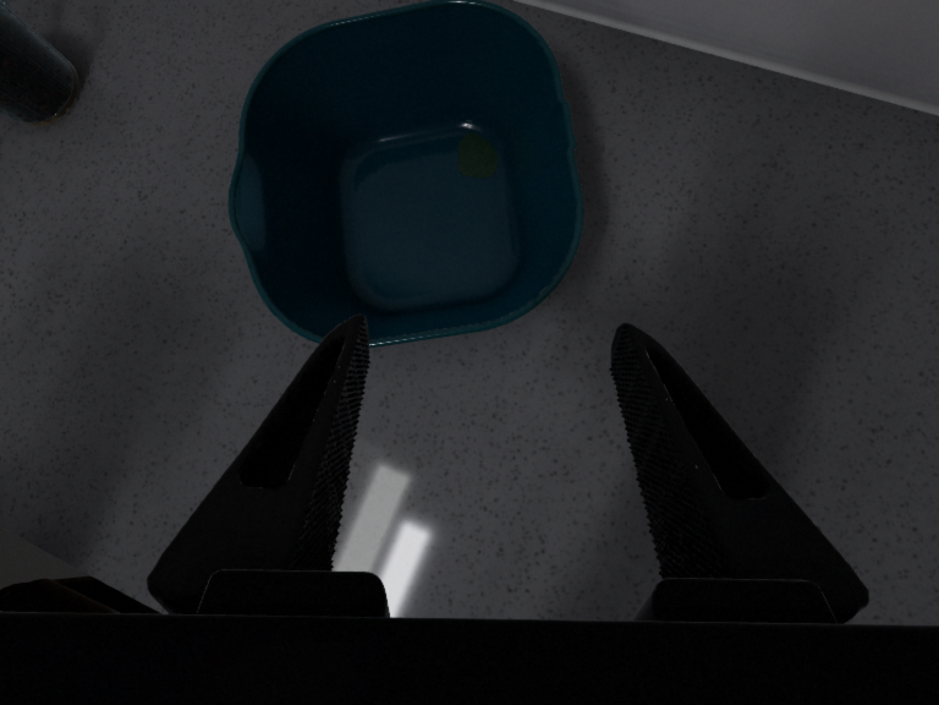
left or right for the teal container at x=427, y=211 left
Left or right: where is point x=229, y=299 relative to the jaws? left
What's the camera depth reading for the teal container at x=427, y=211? 15.6 inches
